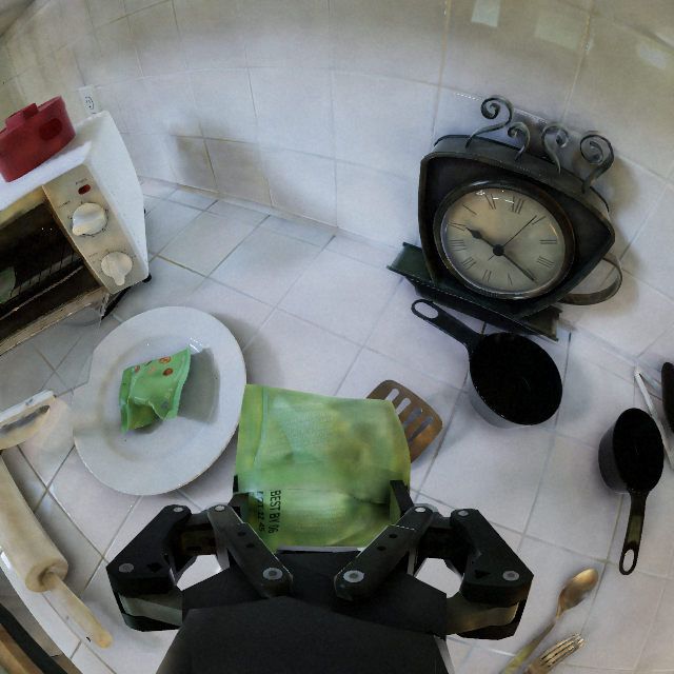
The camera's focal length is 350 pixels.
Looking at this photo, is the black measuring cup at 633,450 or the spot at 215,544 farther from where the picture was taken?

the black measuring cup at 633,450

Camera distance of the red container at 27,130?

approximately 9.0 inches

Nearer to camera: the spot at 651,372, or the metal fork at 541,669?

the metal fork at 541,669

